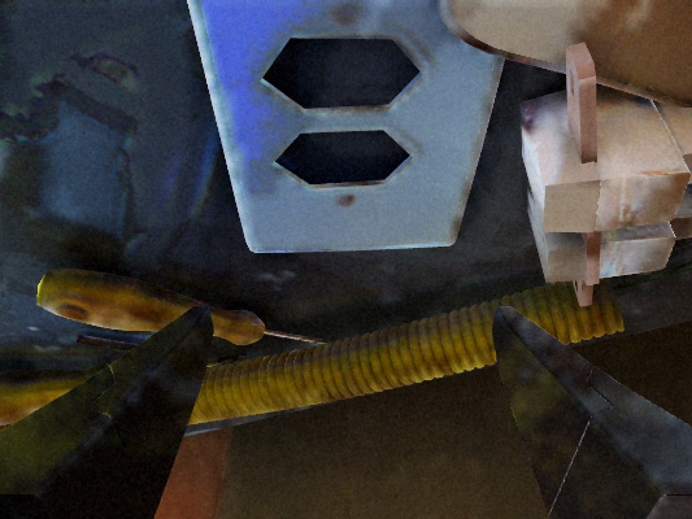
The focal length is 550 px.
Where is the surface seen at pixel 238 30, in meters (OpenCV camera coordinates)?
(-0.024, -0.050, 0.121)

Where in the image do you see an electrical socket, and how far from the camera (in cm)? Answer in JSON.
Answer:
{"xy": [593, 216], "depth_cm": 13.5}

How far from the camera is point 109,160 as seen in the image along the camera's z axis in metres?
0.169

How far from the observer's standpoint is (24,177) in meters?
0.175

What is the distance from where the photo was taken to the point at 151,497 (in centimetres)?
12.4

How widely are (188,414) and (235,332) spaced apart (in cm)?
8.6

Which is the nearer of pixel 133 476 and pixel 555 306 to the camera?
pixel 133 476

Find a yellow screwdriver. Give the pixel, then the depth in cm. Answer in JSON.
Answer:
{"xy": [91, 291], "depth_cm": 20.1}

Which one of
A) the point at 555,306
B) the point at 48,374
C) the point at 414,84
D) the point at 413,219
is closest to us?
the point at 414,84

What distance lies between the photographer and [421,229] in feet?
0.594

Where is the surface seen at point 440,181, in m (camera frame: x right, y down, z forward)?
(0.028, -0.023, 0.163)

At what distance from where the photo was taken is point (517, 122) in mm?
156

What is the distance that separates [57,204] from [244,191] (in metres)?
0.070

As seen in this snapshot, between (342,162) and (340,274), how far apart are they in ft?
0.194

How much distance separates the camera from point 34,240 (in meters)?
0.201

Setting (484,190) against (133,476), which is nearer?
(133,476)

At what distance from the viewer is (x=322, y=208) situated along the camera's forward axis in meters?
0.170

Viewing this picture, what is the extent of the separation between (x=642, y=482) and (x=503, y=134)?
0.102 metres

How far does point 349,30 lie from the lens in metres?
0.123
